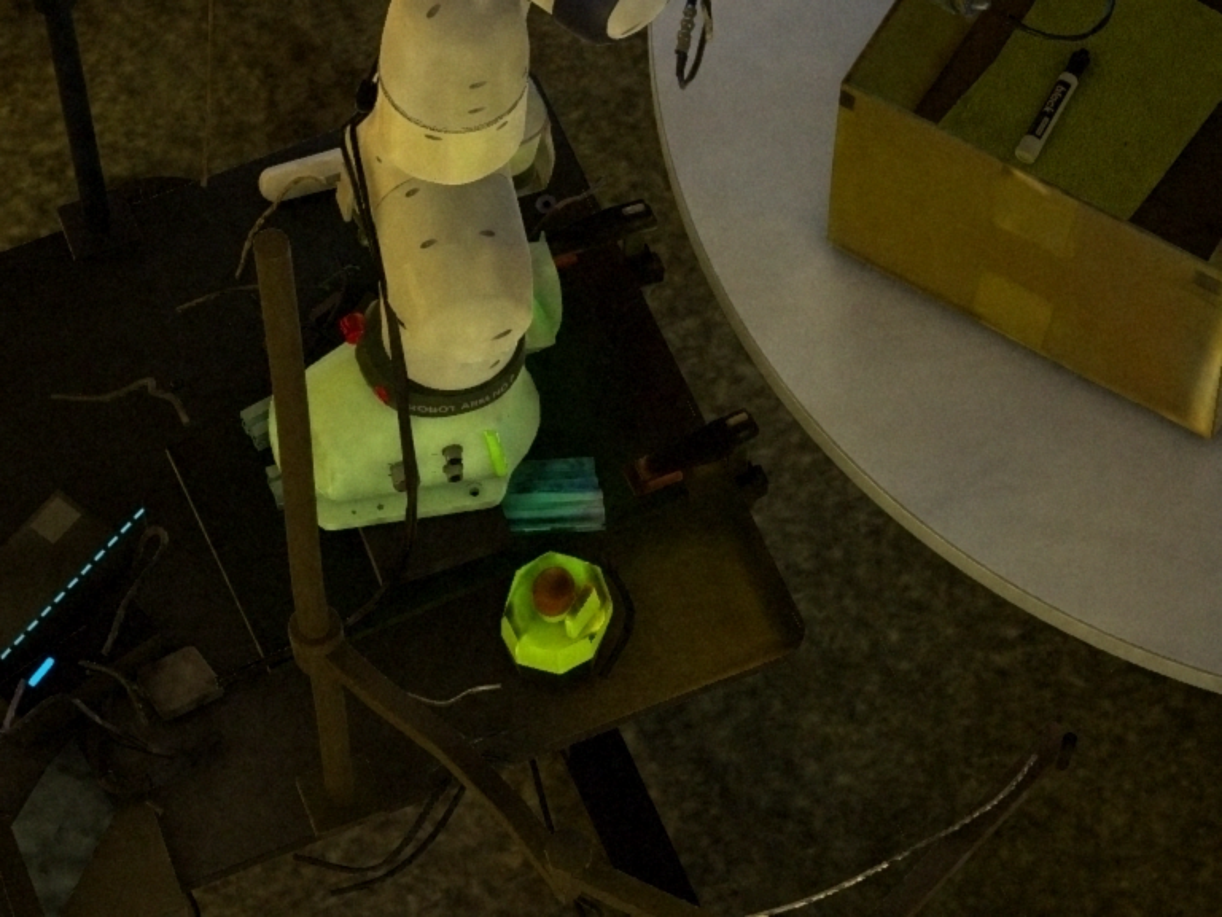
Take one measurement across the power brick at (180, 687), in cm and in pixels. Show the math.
Physical size: about 4.9 cm
Edges: (166, 656), (191, 709)
Size in pixels = sqrt((191 - 166)^2 + (709 - 656)^2) = 59 px
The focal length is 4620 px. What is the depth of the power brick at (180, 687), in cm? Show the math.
Depth = focal length * physical size / size in pixels = 4620 * 4.9 / 59 = 383.7 cm
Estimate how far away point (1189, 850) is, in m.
4.51
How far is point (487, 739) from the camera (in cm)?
376.0
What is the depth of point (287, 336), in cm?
301.9
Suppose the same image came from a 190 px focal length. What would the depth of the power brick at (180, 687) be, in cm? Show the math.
Depth = focal length * physical size / size in pixels = 190 * 4.9 / 59 = 15.8 cm
